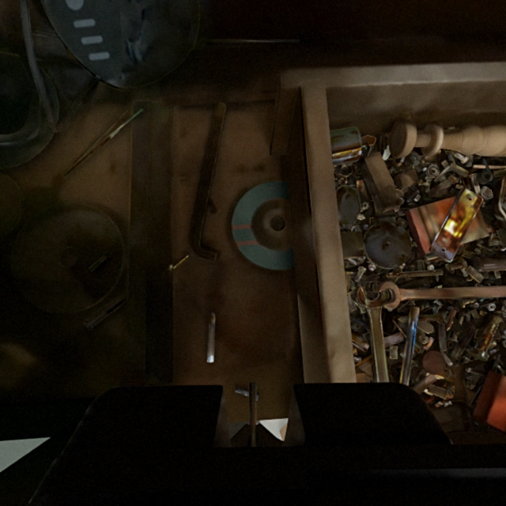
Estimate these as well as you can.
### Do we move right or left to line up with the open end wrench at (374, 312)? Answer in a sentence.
To grasp the open end wrench at (374, 312), the jaws have to slide right.

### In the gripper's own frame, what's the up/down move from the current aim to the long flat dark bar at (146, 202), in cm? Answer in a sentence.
In the tool frame, the long flat dark bar at (146, 202)'s up/down displacement from the approach line is 6.1 cm up.

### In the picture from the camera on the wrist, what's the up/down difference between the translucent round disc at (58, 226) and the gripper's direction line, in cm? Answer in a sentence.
Viewed through the wrist-mounted camera, the translucent round disc at (58, 226) is displaced vertically from the gripper's boresight by 3.9 cm up.

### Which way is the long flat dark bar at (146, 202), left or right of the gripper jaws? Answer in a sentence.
Relative to my fingers, the long flat dark bar at (146, 202) is on my left.

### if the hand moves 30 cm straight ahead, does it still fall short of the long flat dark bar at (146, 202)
No

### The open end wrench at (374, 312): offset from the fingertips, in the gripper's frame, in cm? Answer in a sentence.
In the gripper frame, the offset from the fingertips to the open end wrench at (374, 312) is 11.3 cm right, 2.1 cm down and 13.8 cm forward.

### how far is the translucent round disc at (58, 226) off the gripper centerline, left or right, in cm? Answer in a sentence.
Centering the tool tip on the translucent round disc at (58, 226) calls for a sideways translation of 20.5 cm left.

